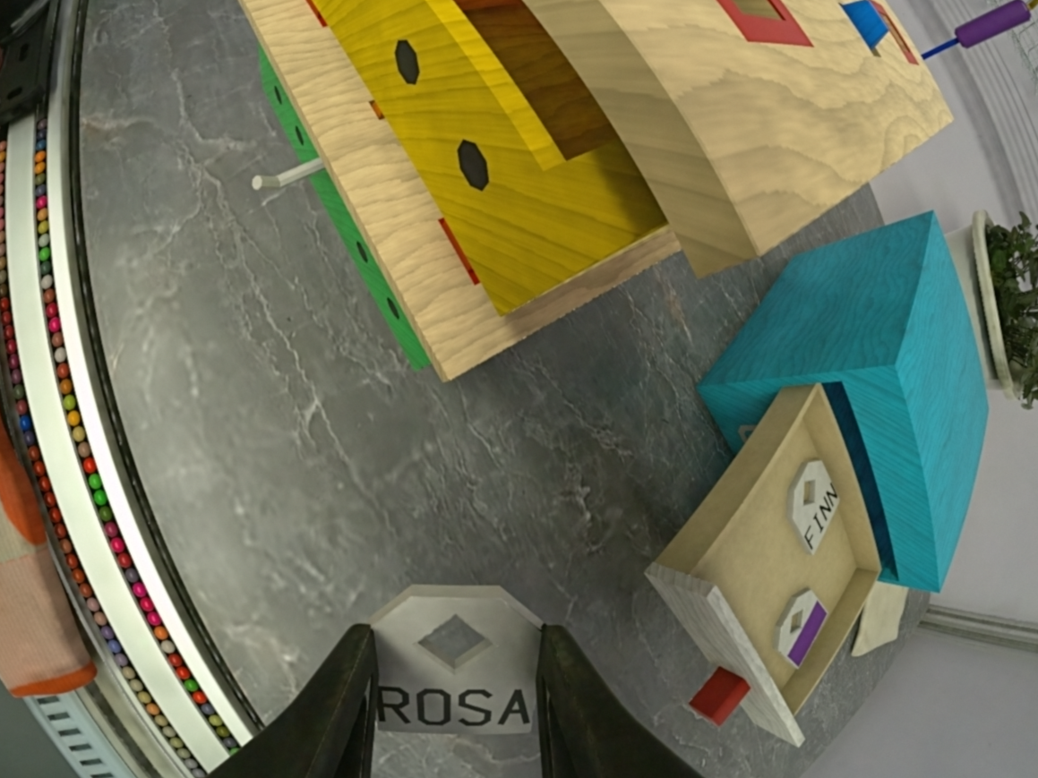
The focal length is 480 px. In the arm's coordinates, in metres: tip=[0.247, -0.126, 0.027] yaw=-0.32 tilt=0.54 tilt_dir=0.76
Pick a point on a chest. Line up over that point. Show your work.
Chest: pixel (901, 432)
Spot straight below the gripper: (385, 531)
Offset right in the image ≈ 0.202 m
Offset up in the image ≈ 0.043 m
Image right, in the arm's axes = (cos(yaw), sin(yaw)) = (cos(-0.32), sin(-0.32)) = (0.949, -0.315)
Image up, in the arm's axes = (-sin(yaw), cos(yaw)) = (0.315, 0.949)
Move = offset right × image right + offset up × image up = 0.202 × (0.949, -0.315) + 0.043 × (0.315, 0.949) = (0.205, -0.023) m
Target = tip + move = (0.247, -0.126) + (0.205, -0.023) = (0.452, -0.149) m
Distance to move = √(0.205² + (-0.023)²) = 0.206 m
Lined up already (within 0.02 m)? 0.206 ≥ 0.02, so no
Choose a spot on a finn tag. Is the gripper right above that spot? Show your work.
Finn tag: pixel (820, 493)
Spot straight below the gripper: (385, 531)
Offset right in the image ≈ 0.210 m
Offset up in the image ≈ 0.011 m
Image right, in the arm's axes = (cos(yaw), sin(yaw)) = (cos(-0.32), sin(-0.32)) = (0.949, -0.315)
Image up, in the arm's axes = (-sin(yaw), cos(yaw)) = (0.315, 0.949)
Move = offset right × image right + offset up × image up = 0.210 × (0.949, -0.315) + 0.011 × (0.315, 0.949) = (0.203, -0.056) m
Target = tip + move = (0.247, -0.126) + (0.203, -0.056) = (0.450, -0.182) m
Distance to move = √(0.203² + (-0.056)²) = 0.211 m
Lined up (within 0.02 m)? 0.211 ≥ 0.02, so no
